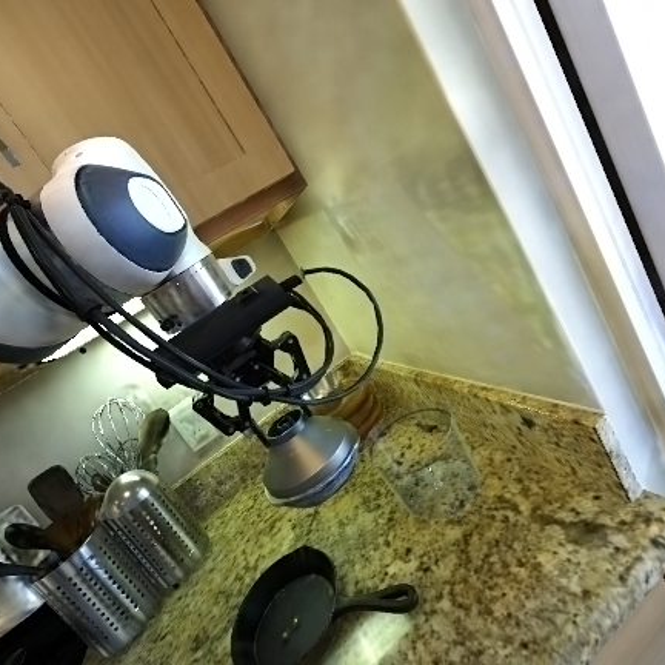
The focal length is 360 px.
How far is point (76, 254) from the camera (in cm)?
23.3
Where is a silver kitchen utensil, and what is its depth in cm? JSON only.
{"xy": [122, 491], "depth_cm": 55.8}
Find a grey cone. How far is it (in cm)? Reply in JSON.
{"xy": [288, 481], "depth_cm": 40.2}
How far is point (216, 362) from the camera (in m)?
0.373
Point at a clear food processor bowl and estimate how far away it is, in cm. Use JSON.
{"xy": [424, 436], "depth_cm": 56.6}
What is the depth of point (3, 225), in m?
0.235
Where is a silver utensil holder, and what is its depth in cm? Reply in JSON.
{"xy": [80, 602], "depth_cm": 57.4}
